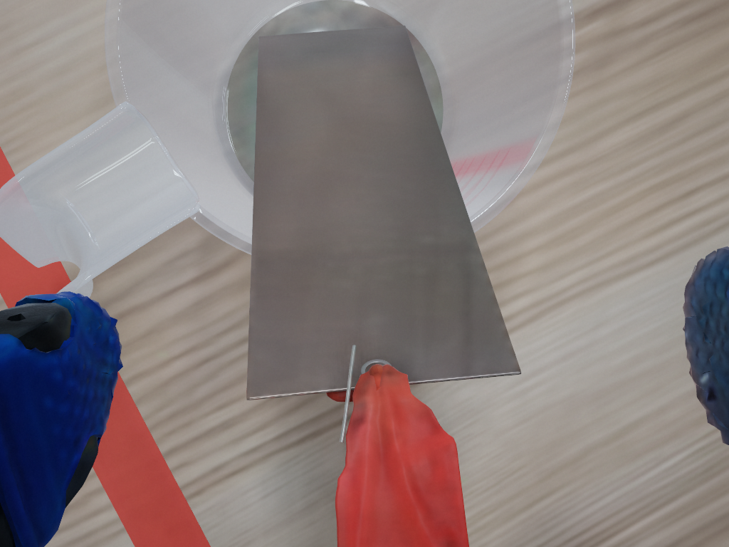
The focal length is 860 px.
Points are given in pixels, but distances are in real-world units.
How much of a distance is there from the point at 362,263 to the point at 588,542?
15.2 centimetres

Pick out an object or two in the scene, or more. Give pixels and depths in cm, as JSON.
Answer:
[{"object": "metal strip", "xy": [407, 263], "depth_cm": 16.3}]

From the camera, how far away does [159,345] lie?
260mm

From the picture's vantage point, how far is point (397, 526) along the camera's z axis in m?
0.12

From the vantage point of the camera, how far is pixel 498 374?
0.451 ft

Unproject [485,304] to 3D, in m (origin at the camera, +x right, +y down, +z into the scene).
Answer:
(0.021, 0.005, 0.152)

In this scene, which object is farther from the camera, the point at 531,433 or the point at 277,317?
the point at 531,433

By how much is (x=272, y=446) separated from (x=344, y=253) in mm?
114

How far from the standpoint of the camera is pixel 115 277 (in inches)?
10.20

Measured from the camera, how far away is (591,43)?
26.5 cm

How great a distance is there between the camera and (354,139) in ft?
0.67

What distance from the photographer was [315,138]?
0.670ft

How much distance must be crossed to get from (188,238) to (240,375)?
44 mm

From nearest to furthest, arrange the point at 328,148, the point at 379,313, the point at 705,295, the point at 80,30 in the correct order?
1. the point at 705,295
2. the point at 379,313
3. the point at 328,148
4. the point at 80,30

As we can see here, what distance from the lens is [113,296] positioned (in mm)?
259

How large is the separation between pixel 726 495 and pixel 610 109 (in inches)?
4.95

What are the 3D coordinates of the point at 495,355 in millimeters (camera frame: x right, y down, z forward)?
(21, 13, 141)

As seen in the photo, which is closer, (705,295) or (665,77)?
(705,295)
